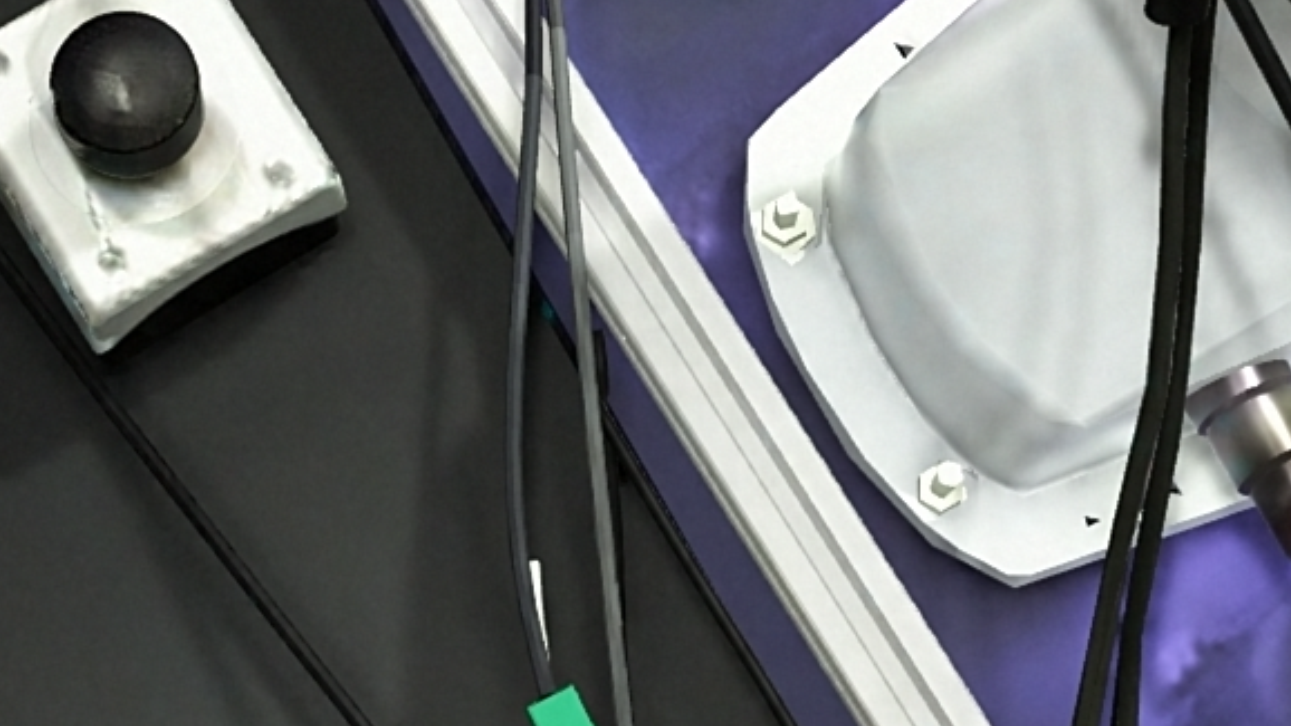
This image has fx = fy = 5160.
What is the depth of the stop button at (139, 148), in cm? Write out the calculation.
Actual size ≈ 7.6 cm
Opposite edges: (16, 225), (271, 67)
Size in the image = √((271 - 16)² + (225 - 67)²) = 300 px
Depth = focal length × actual size / size in the image = 5160 × 7.6 / 300 = 130.7 cm
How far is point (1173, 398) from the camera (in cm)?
117.9
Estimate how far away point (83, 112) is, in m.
1.271
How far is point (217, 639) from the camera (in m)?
1.341
